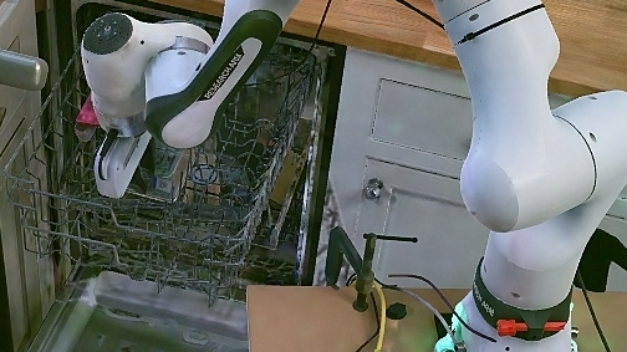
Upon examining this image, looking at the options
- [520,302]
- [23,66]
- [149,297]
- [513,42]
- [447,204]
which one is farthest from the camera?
[149,297]

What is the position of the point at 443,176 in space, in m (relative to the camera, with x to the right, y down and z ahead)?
(0.205, 0.000, 2.142)

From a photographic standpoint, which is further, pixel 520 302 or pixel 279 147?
pixel 279 147

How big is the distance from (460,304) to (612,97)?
331mm

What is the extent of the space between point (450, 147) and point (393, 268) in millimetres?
312

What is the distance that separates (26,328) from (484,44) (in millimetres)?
1295

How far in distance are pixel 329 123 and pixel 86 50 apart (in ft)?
1.955

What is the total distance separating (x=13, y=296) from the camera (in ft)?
7.742

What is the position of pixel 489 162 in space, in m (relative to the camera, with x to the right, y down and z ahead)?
(0.188, -0.015, 1.450)

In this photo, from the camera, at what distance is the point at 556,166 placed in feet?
4.780

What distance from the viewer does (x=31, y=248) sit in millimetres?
2369

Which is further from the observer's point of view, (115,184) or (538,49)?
(115,184)

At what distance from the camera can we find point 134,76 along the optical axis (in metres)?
1.805

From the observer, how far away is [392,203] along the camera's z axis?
2225mm

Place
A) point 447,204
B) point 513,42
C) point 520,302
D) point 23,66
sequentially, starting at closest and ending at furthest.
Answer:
point 23,66 → point 513,42 → point 520,302 → point 447,204

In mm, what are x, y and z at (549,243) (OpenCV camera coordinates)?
(273, 78, 1568)

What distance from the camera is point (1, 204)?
2191 mm

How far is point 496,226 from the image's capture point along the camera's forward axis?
1.470m

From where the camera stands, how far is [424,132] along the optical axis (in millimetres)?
2093

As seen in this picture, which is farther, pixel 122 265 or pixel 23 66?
pixel 122 265

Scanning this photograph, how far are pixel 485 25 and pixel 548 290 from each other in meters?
0.334

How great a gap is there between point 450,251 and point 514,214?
2.700 feet

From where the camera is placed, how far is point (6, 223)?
7.338 feet
